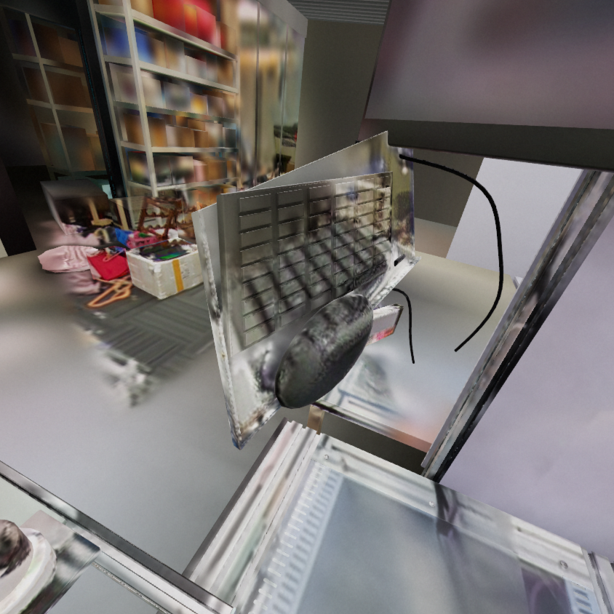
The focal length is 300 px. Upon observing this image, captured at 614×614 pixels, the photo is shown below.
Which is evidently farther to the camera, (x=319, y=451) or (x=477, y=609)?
(x=319, y=451)

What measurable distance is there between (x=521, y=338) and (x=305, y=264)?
29.4 cm

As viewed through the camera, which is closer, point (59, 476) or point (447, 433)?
point (447, 433)

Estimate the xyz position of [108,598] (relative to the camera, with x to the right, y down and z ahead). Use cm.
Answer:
(-57.6, 86.0, 88.9)

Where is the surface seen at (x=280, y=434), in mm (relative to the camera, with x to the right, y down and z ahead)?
(-45, 243, 556)

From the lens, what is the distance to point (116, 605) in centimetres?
87.7

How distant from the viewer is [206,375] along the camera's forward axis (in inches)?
66.56

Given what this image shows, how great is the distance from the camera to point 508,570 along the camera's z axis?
386 mm

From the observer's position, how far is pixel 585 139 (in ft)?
0.646

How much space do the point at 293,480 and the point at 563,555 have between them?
42.2cm

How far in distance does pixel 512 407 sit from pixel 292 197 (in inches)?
15.32

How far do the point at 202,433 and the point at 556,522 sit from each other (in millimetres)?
1304

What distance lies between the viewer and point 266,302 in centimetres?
21.7

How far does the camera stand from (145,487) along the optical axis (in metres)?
1.161

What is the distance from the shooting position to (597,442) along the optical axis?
1.133 ft

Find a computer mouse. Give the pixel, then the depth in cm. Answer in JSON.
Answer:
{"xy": [331, 343], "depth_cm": 22.3}

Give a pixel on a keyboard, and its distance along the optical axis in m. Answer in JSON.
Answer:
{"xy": [295, 257], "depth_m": 0.232}

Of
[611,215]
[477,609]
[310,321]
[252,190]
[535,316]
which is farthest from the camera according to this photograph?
[477,609]

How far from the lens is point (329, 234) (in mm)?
255
